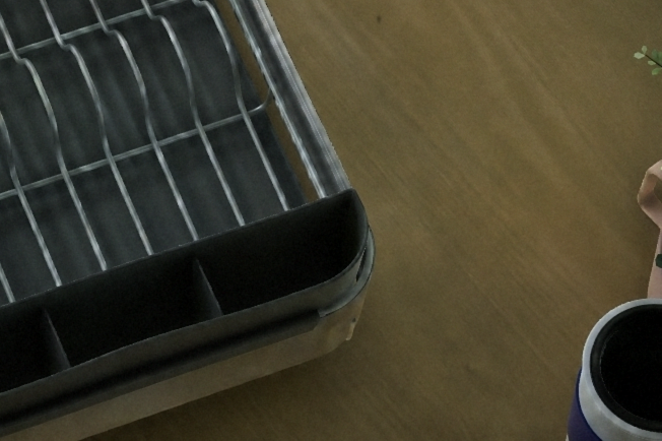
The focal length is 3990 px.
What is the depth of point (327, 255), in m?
2.423
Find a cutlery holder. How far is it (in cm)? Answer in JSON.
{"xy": [217, 297], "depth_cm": 241.2}
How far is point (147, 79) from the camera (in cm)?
253.7
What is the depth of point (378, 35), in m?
2.595
